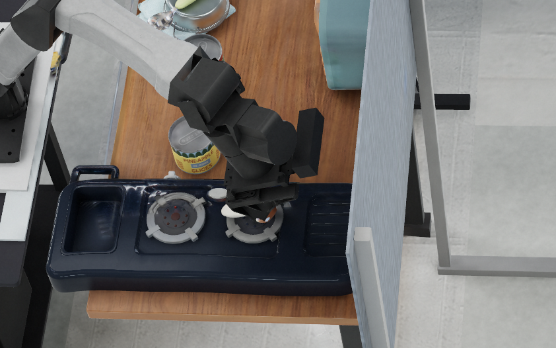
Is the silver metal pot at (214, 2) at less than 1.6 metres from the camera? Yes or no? No.
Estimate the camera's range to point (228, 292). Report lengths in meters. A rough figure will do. 3.0
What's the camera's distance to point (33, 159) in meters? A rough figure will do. 3.2
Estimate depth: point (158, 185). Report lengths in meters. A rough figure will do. 3.1
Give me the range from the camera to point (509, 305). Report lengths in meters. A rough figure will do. 3.7
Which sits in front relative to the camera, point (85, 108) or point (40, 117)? point (40, 117)
